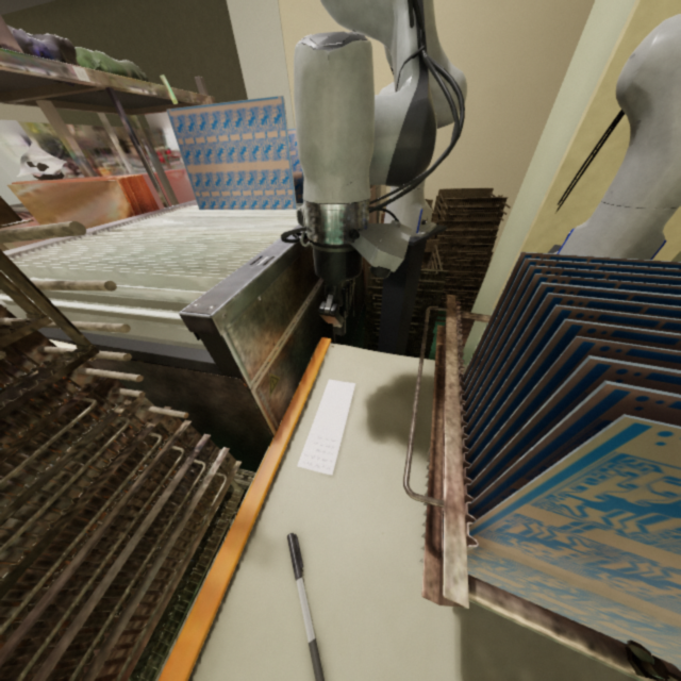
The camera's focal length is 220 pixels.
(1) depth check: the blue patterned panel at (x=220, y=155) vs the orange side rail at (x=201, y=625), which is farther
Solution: The blue patterned panel.
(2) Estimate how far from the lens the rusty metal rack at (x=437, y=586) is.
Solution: About 20.2 cm.
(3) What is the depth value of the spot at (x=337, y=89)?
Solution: About 20.4 cm.
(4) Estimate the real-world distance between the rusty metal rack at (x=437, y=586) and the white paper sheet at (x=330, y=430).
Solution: About 29.5 cm.
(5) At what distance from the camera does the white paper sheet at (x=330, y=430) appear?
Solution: About 47.4 cm.
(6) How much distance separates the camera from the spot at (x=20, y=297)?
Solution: About 25.1 cm.
